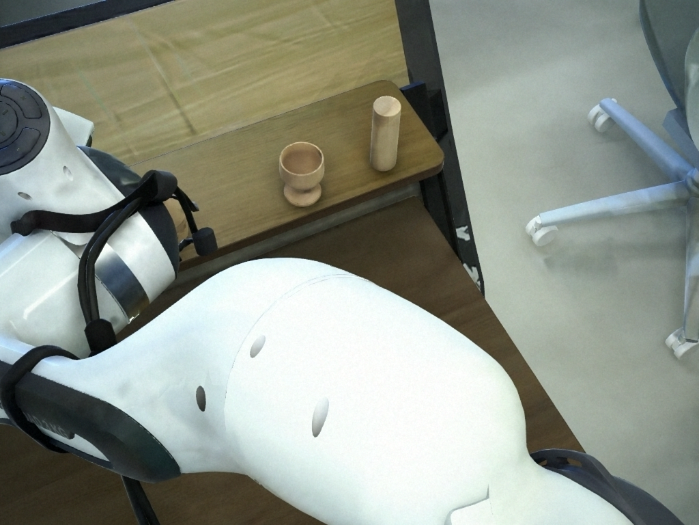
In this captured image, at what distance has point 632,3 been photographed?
2.483 meters

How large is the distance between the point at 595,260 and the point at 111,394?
1.682 meters

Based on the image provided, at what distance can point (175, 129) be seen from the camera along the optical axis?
1.094 metres

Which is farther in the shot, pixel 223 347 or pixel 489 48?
pixel 489 48

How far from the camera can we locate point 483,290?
1303 millimetres

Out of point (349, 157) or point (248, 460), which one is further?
point (349, 157)

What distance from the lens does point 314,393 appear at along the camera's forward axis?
1.292ft

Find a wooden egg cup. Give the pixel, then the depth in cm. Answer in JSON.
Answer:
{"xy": [310, 169], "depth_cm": 104.2}

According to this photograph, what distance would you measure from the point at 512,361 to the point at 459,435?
740mm

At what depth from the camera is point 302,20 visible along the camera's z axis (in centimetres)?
111.5

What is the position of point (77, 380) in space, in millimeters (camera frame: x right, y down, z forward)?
(-141, 61, 501)

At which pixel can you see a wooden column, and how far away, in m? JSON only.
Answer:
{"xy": [387, 119], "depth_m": 1.007}

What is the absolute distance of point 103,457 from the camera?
51.1 cm

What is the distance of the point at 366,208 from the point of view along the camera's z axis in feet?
3.956

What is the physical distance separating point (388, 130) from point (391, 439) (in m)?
0.684

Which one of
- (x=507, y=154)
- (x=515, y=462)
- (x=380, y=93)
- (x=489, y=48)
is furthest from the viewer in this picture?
(x=489, y=48)

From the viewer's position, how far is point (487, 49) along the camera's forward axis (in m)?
2.373

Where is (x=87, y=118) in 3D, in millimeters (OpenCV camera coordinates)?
(-287, -157, 1056)

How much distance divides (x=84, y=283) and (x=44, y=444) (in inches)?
3.90
